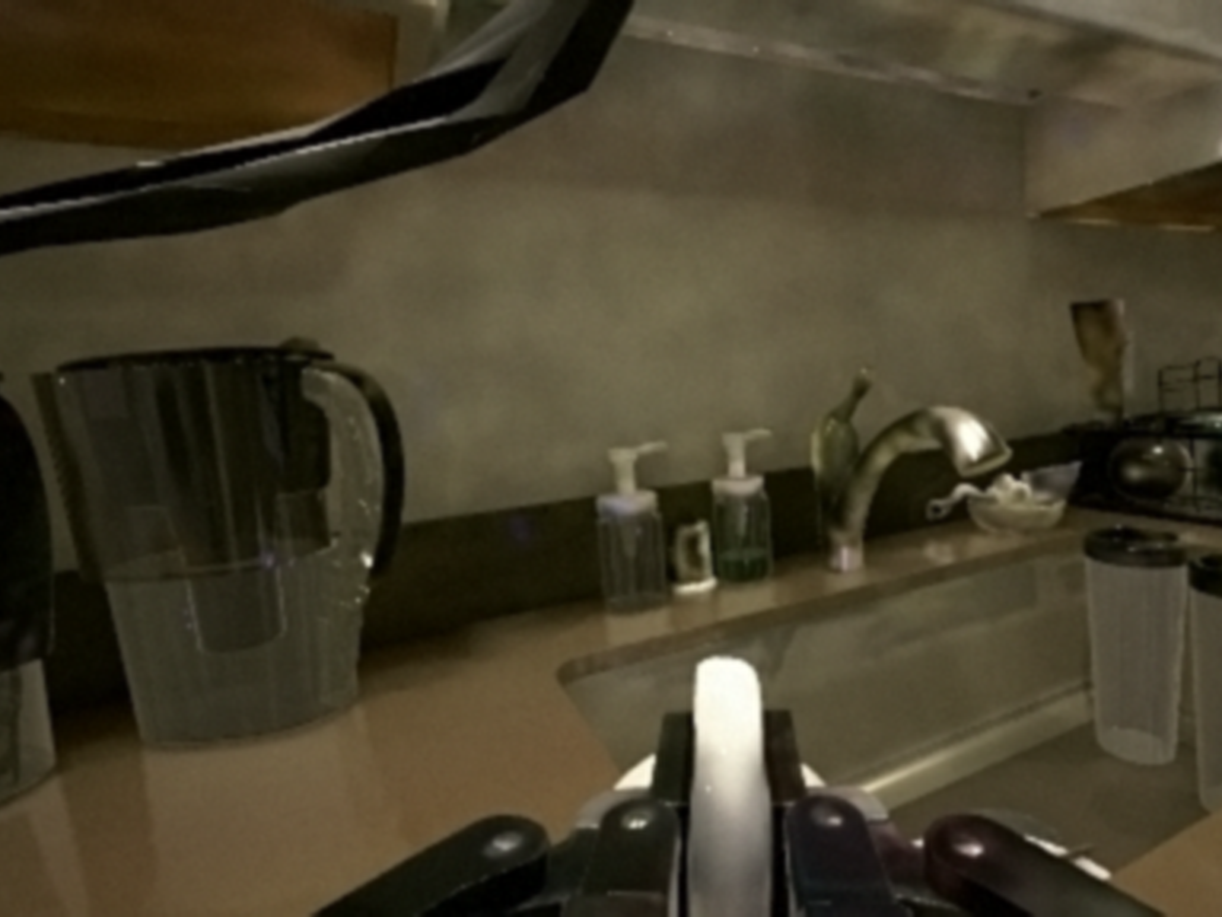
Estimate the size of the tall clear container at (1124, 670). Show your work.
True size ≈ 25.4 cm
Opposite edges: (1136, 526), (1136, 760)
Size in pixels = 760 - 526 = 234 px
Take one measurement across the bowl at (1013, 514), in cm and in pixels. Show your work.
True size ≈ 7.7 cm
Opposite edges: (1001, 474), (1011, 534)
Size in pixels = sqrt((1011 - 1001)^2 + (534 - 474)^2) = 61 px
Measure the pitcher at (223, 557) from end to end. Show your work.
True size ≈ 25.4 cm
Opposite edges: (211, 363), (235, 741)
Size in pixels = sqrt((235 - 211)^2 + (741 - 363)^2) = 379 px
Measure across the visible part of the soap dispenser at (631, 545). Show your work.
True size ≈ 16.2 cm
Opposite edges: (631, 446), (631, 611)
Size in pixels = 611 - 446 = 165 px
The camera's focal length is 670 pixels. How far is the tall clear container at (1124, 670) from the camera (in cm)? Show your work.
Depth = focal length * true size / size in pixels = 670 * 25.4 / 234 = 72.7 cm
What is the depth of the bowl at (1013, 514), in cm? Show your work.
Depth = focal length * true size / size in pixels = 670 * 7.7 / 61 = 84.6 cm
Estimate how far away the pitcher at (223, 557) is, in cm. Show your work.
Depth = focal length * true size / size in pixels = 670 * 25.4 / 379 = 44.9 cm
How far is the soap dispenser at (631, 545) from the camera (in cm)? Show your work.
Depth = focal length * true size / size in pixels = 670 * 16.2 / 165 = 65.8 cm
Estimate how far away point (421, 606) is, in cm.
64.7
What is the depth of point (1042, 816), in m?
0.65
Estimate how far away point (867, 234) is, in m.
0.87
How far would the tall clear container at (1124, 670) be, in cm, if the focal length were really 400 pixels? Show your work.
Depth = focal length * true size / size in pixels = 400 * 25.4 / 234 = 43.4 cm
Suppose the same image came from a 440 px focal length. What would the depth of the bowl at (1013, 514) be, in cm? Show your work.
Depth = focal length * true size / size in pixels = 440 * 7.7 / 61 = 55.5 cm
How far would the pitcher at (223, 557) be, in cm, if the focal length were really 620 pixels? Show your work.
Depth = focal length * true size / size in pixels = 620 * 25.4 / 379 = 41.6 cm
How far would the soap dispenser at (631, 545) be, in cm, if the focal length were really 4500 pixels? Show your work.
Depth = focal length * true size / size in pixels = 4500 * 16.2 / 165 = 441.8 cm
